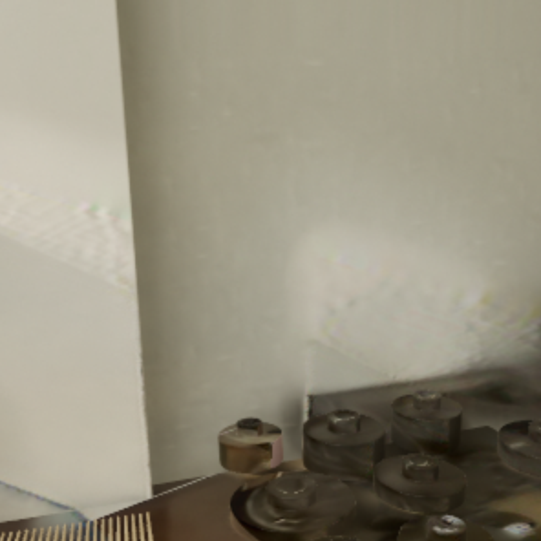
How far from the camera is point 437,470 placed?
86.0 cm

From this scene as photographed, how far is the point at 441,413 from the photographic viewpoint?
38.82 inches

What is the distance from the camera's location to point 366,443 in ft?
3.00

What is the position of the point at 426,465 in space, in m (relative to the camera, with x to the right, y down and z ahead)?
(0.196, 0.244, 0.872)

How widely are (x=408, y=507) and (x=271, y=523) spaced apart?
0.17 metres

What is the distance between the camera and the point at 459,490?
0.84 meters

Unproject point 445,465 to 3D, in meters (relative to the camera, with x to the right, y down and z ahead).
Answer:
(0.227, 0.253, 0.903)

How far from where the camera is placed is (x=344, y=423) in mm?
939

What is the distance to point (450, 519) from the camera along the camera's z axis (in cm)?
74.2

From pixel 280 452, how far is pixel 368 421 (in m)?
0.13

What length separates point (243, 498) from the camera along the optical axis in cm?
84.7

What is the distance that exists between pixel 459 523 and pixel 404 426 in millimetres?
257

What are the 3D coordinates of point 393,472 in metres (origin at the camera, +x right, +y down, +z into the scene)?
(0.156, 0.255, 0.879)

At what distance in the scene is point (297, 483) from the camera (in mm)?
848

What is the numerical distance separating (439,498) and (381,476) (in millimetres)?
79

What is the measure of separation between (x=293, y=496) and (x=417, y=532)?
0.484 feet

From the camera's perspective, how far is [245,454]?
0.92 meters

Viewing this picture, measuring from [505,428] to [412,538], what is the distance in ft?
1.06
